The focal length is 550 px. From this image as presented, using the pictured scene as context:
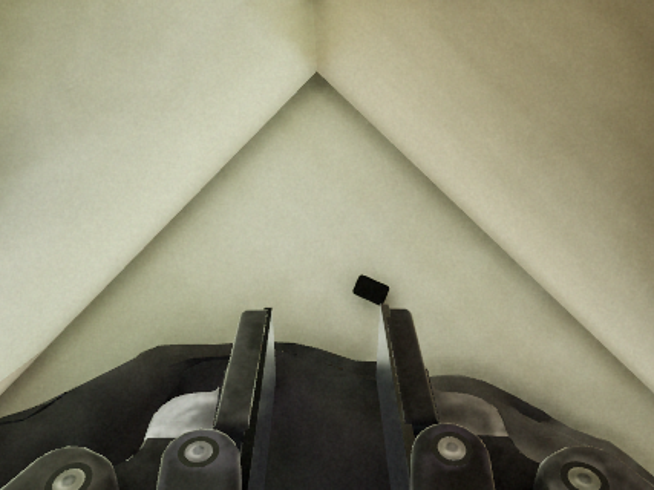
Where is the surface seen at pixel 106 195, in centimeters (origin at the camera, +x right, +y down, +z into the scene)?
(-5.5, -1.2, 13.6)

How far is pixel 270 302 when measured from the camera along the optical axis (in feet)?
0.64

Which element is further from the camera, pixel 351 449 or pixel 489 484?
pixel 351 449

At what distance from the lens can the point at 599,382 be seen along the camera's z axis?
0.636 feet

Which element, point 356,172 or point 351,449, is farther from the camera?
point 356,172

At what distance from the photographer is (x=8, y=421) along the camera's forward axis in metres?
0.13

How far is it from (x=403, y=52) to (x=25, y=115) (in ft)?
0.26

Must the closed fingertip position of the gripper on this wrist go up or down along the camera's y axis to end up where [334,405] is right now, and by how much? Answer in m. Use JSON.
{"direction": "down", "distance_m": 0.022}

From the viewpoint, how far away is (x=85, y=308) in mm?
196

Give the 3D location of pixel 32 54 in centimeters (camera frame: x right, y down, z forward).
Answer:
(-4.2, -2.7, 7.8)

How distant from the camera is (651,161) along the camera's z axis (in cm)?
8.6

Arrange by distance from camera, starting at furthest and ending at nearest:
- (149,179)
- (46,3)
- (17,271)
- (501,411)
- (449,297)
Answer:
(449,297), (501,411), (149,179), (17,271), (46,3)

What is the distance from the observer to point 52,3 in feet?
0.24

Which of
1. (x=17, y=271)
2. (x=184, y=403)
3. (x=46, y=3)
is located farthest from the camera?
(x=17, y=271)

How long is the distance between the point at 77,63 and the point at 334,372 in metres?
0.11

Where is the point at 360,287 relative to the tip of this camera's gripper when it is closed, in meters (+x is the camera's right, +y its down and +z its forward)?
(0.012, -0.008, 0.061)

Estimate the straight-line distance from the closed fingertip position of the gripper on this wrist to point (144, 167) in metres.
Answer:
0.07

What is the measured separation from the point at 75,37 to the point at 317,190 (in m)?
0.12

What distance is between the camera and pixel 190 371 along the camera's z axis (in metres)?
0.16

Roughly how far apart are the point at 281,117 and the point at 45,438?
0.12m

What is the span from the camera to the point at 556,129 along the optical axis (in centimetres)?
10.0

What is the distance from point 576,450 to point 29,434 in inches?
4.77

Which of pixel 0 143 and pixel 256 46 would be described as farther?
pixel 256 46

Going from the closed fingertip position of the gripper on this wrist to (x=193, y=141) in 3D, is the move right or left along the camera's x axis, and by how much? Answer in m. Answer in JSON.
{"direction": "left", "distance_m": 0.038}

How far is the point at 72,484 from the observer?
77 mm

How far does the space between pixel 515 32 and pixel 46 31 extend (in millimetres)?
70

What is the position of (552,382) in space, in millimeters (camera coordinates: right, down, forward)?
(79, 48, 194)
